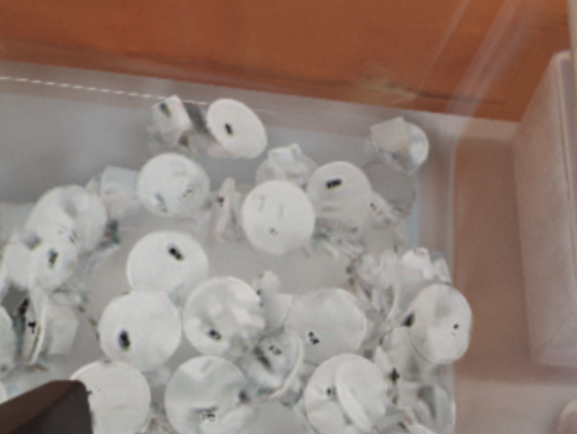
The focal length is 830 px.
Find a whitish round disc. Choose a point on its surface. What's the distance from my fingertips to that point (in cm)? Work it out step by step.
Where the fingertips would meet: at (424, 413), depth ≈ 10.8 cm
Whitish round disc: at (210, 382), depth ≈ 31.8 cm
Ahead = object depth − fingertip depth = 31.8 − 10.8 = 21.0 cm
Right of the fingertips ≈ -6.2 cm
Down from the fingertips ≈ 2.8 cm
Straight-line distance = √(ahead² + right² + down²) = √(21.0² + (-6.2)² + 2.8²) = 22.1 cm
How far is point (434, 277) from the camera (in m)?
0.347
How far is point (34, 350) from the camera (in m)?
0.334
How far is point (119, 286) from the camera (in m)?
0.361
